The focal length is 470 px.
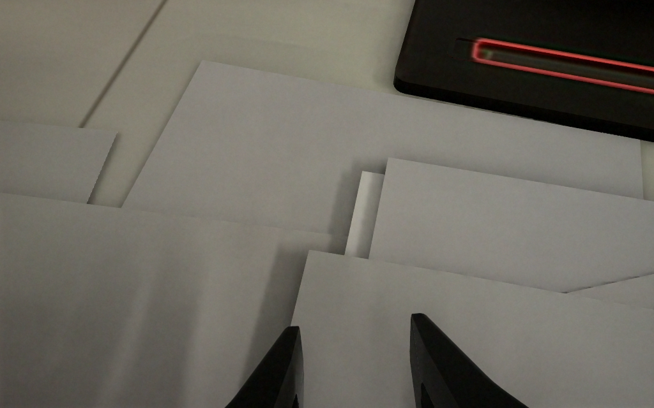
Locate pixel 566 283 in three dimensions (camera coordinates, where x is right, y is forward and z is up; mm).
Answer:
(85, 165, -28)

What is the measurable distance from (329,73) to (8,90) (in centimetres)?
16.3

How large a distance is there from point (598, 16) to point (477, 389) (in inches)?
9.42

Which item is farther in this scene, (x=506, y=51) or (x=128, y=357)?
(x=506, y=51)

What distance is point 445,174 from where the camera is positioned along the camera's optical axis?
0.188 m

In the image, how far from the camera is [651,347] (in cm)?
15.1

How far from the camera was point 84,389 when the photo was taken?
0.531ft

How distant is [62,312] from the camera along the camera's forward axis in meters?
0.176

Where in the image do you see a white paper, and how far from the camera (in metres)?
[637,291], 0.161 metres

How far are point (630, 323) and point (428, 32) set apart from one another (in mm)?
159

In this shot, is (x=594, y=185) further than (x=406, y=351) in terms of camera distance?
Yes

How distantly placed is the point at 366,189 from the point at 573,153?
0.309 ft

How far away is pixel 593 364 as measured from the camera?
149 mm

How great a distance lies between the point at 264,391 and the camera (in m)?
0.078

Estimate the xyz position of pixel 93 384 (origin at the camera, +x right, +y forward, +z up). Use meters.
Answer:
(-0.081, 0.163, -0.063)

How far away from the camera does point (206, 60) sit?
239mm

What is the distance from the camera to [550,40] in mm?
232

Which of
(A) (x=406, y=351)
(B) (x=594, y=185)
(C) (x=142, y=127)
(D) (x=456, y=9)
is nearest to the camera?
(A) (x=406, y=351)
